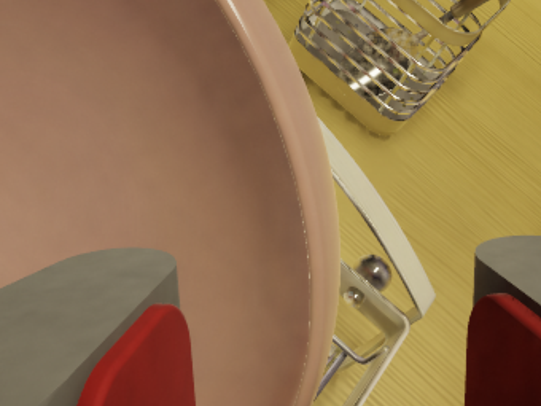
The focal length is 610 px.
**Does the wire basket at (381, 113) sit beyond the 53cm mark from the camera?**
no

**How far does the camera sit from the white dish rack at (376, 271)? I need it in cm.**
approx. 25.7cm

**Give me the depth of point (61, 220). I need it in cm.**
approx. 19.2cm

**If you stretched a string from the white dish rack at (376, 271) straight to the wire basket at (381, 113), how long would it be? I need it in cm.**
approx. 16.4cm

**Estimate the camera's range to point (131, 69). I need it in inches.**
approx. 6.3in

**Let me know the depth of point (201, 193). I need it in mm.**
approx. 165mm

